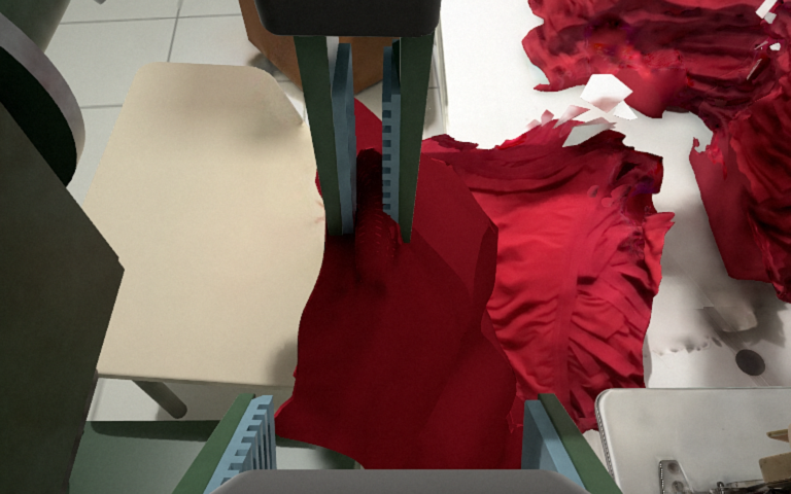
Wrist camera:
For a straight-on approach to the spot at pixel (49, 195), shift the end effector sixteen centimetres left and three centimetres up.
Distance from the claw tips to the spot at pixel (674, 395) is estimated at thirty-eight centimetres.
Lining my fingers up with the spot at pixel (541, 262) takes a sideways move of twelve centimetres right.
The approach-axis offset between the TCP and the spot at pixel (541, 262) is thirty-six centimetres.
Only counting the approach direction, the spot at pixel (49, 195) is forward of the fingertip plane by sixteen centimetres.
